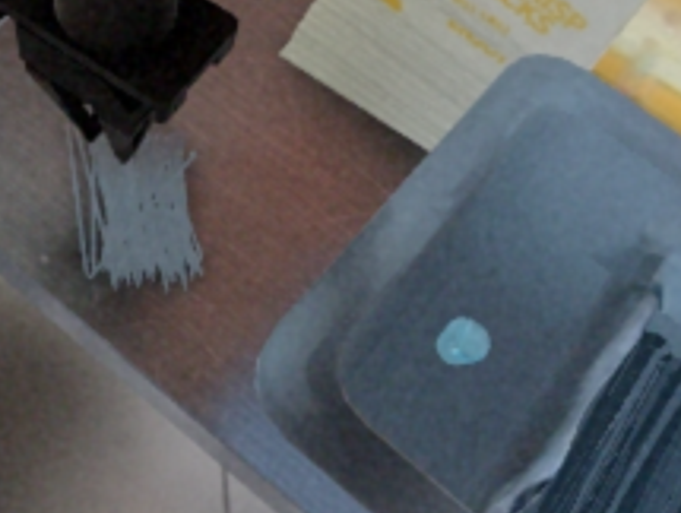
**Distance, pixel <403, 429> to pixel <112, 1> in mm?**
~272 mm.

**Could you check if pixel <574, 11> is closer to the camera than 1100 mm?**
Yes.

**Estimate the distance from the camera to pixel <486, 381>. I need it in mm.**
~414 mm.

**In three-dimensional space, how far apart are pixel <178, 39> and pixel <426, 235> in mm?**
~150 mm.

**Let me check the distance from pixel <574, 11> to pixel <486, 381>. I need it in mm.**
~236 mm.

**What is the depth value of pixel <426, 235> in mm?**
~331 mm.

**Along the viewing direction, how far away is pixel <663, 261> in mm?**
~439 mm.

